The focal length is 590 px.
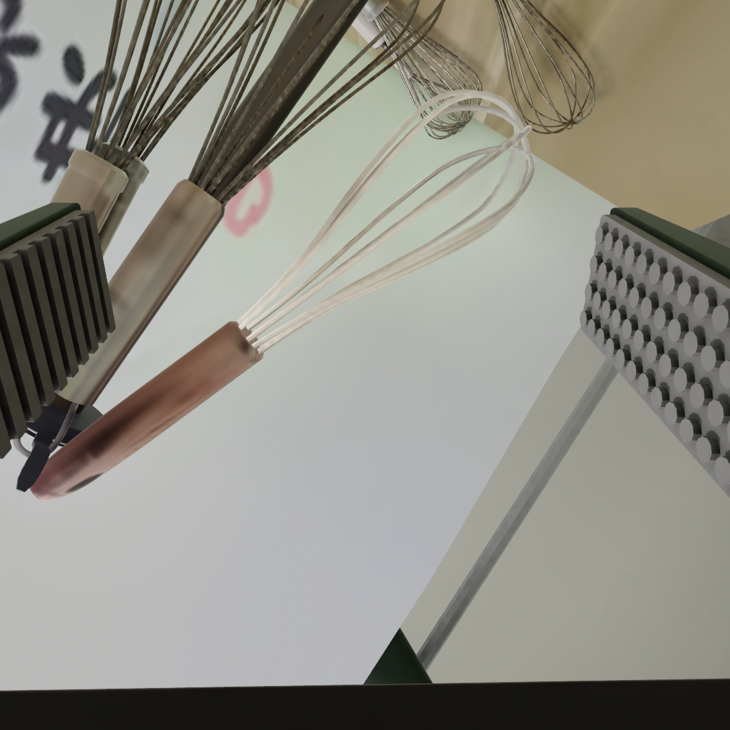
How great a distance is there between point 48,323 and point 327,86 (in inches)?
6.35

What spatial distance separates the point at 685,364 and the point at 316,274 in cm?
17.5

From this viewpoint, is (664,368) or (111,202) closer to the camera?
(664,368)

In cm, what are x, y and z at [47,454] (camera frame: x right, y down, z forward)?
(-11.5, 3.2, 21.6)

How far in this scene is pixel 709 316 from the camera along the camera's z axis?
72 mm

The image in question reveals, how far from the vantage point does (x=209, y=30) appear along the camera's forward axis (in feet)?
0.866

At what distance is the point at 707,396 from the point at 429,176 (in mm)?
192

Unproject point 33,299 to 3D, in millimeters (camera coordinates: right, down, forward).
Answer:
(-46, -9, 82)

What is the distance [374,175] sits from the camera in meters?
0.210

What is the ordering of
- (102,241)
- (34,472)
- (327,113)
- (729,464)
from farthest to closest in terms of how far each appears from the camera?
(102,241) > (327,113) > (34,472) > (729,464)

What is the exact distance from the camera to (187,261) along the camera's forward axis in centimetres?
22.1

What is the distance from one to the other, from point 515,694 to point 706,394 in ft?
0.199

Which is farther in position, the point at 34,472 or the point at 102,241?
the point at 102,241

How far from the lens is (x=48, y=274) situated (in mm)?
84

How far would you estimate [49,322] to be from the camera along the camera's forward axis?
8.5 cm

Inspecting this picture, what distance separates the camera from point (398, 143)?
23.4cm

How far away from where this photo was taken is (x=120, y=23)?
0.223 meters

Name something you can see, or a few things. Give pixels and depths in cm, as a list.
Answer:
- white wire whisk (151,404): 22.2 cm
- beige handled whisk (106,178): 23.5 cm
